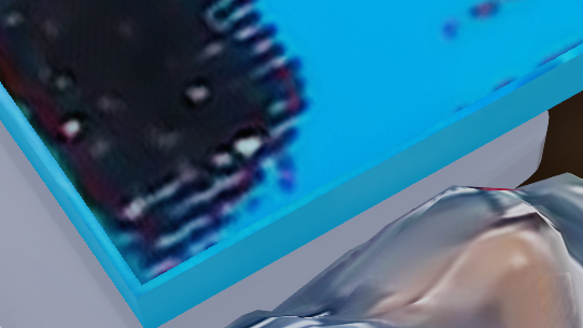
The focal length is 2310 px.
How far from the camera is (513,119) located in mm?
393

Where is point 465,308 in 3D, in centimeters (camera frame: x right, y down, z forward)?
(2.6, 2.2, 34.7)

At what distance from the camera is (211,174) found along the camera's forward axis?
15.03 inches

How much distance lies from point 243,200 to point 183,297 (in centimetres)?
2.0

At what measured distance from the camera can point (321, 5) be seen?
1.312ft

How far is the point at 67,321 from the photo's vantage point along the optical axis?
0.376m

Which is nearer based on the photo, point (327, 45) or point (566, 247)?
point (566, 247)

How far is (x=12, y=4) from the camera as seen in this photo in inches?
15.69

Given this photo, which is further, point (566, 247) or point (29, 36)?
point (29, 36)

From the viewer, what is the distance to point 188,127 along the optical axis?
38.6 cm

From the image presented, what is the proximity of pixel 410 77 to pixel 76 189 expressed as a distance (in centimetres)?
6.0

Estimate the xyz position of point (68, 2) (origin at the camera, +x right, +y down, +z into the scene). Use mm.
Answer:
(-39, -28, 399)

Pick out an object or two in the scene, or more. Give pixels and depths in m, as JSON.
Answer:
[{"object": "blue tray", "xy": [417, 30], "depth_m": 0.398}]

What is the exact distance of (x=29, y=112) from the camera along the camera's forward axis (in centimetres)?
38.7

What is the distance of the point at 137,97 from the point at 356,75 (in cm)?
3.7

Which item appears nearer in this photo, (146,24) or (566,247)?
(566,247)

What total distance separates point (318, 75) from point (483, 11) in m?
0.032

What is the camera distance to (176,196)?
38.0cm
